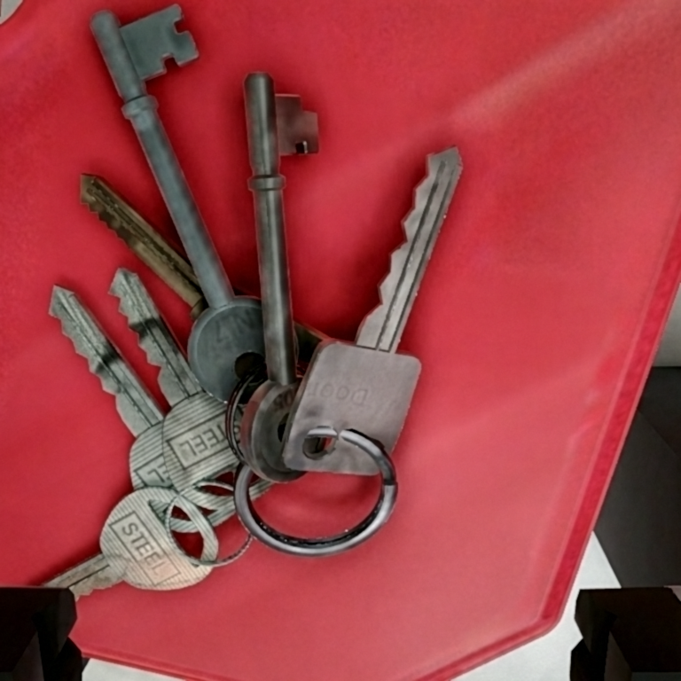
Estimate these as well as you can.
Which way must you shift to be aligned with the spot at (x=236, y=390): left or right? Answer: Left.
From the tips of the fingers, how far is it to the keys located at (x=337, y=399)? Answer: Around 0.044 m.
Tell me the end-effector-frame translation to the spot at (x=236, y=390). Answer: Left by 0.016 m, up by 0.016 m, forward by 0.043 m.
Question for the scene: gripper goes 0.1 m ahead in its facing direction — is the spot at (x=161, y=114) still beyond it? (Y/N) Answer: N.
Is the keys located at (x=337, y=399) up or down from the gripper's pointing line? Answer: Up.
